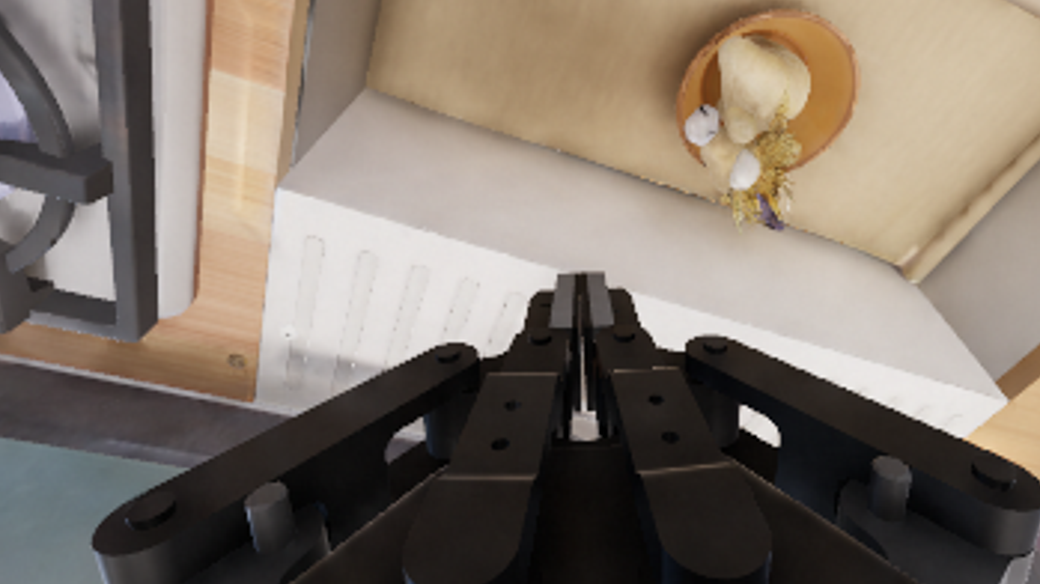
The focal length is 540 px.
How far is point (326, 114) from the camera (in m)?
0.205
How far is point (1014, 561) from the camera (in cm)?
7.1
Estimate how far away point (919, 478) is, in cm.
7.7
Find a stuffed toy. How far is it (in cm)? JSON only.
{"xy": [734, 156], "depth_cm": 23.2}
